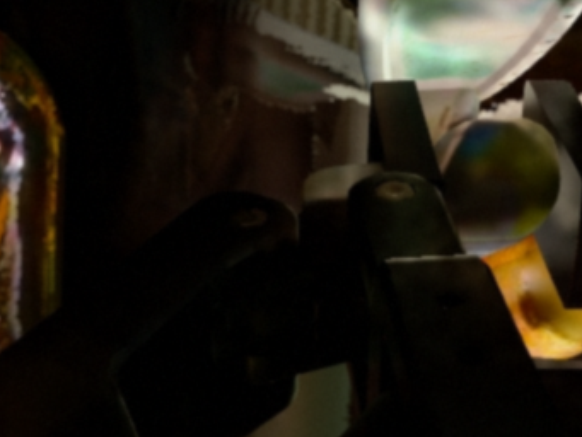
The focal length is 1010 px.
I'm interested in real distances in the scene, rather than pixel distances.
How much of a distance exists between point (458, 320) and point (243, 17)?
0.08m

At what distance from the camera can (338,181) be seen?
0.464ft

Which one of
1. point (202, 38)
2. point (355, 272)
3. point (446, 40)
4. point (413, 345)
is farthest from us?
point (446, 40)

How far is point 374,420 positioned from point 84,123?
0.07 meters

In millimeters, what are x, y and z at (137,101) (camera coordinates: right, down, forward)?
(-22, -17, 148)

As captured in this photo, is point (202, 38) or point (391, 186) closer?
point (391, 186)

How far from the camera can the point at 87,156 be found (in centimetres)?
14.5

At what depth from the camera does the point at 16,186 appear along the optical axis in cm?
14.2

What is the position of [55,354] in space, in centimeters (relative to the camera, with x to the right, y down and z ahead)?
(-2.3, 1.3, 9.9)

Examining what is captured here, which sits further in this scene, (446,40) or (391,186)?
(446,40)

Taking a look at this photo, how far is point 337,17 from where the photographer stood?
0.20 metres

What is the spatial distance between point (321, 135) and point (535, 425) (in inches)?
4.34

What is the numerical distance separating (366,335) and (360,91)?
9.0 centimetres

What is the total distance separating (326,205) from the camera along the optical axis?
0.445ft

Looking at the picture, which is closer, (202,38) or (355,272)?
(355,272)

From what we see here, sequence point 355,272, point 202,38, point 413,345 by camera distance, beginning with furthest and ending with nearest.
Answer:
point 202,38, point 355,272, point 413,345

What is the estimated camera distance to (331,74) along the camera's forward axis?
0.637 feet

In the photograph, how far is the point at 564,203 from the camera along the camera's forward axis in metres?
0.15

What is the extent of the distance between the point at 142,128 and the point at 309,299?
0.04 m

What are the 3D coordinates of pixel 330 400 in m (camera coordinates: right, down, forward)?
(0.007, 0.034, 0.189)

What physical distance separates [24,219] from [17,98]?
17 mm

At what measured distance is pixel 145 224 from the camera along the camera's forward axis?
0.481 ft

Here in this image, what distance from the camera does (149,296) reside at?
0.11 meters
